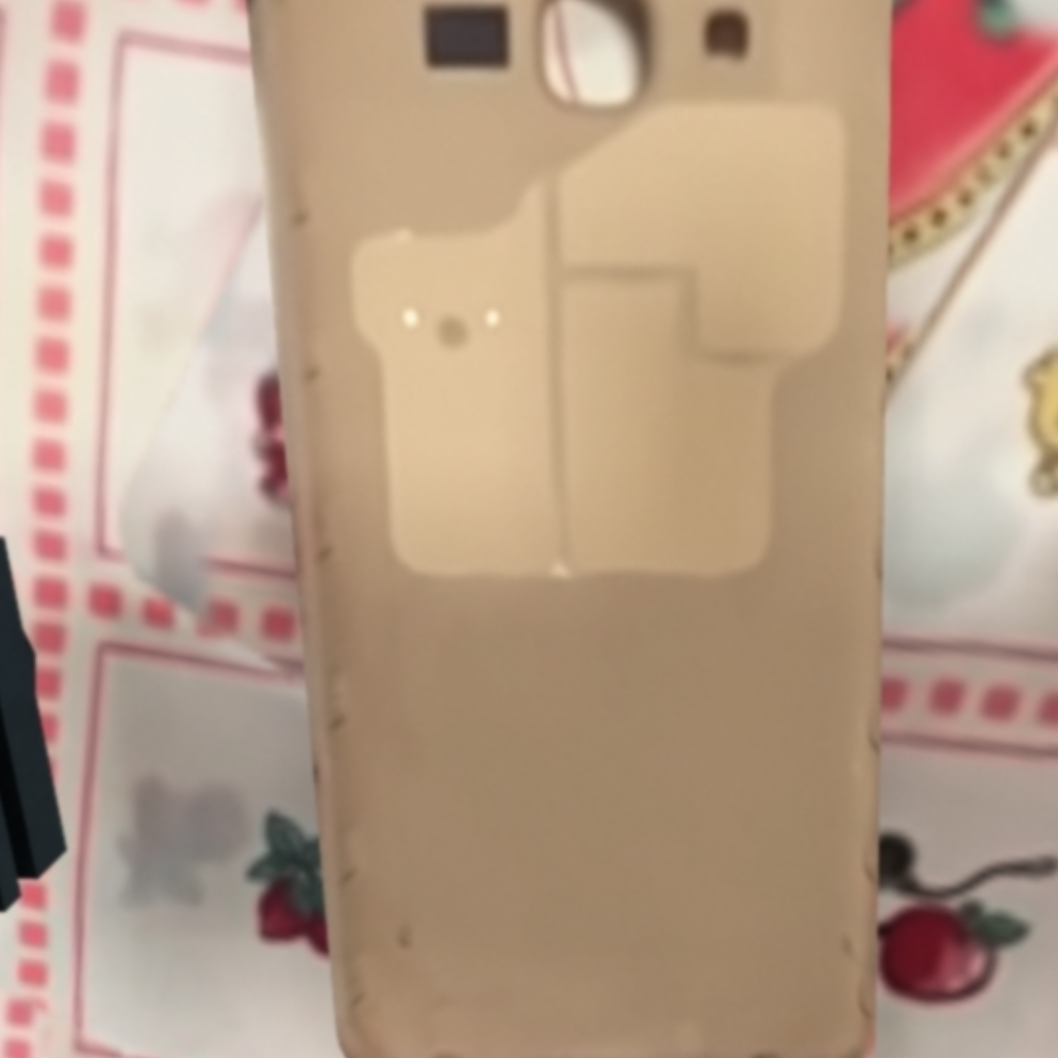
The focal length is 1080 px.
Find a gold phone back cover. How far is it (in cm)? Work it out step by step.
Pixel: (661, 639)
Edges: (290, 491), (884, 491)
Apparent size = 884 - 290 = 594 px
Real size ≈ 7.6 cm
Depth = focal length * real size / apparent size = 1080 * 7.6 / 594 = 13.8 cm
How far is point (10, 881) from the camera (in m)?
0.07
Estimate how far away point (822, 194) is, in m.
0.13
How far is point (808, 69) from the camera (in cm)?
13.0
